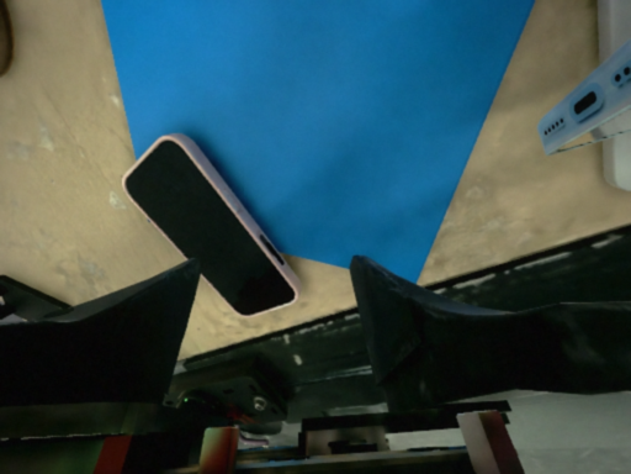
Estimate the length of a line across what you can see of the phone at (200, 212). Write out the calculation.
Physical size ≈ 15.1 cm
Edges: (145, 152), (286, 306)
Size in the image = √((286 − 145)² + (306 − 152)²) = 209 px
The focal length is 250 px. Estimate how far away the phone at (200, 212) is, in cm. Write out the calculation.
Depth = focal length × physical size ÷ size in the image = 250 × 15.1 ÷ 209 = 18.1 cm
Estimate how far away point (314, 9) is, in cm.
12.6
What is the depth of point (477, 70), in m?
0.122
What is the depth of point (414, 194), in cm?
15.5
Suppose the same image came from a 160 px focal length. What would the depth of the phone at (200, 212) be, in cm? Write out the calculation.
Depth = focal length × physical size ÷ size in the image = 160 × 15.1 ÷ 209 = 11.6 cm
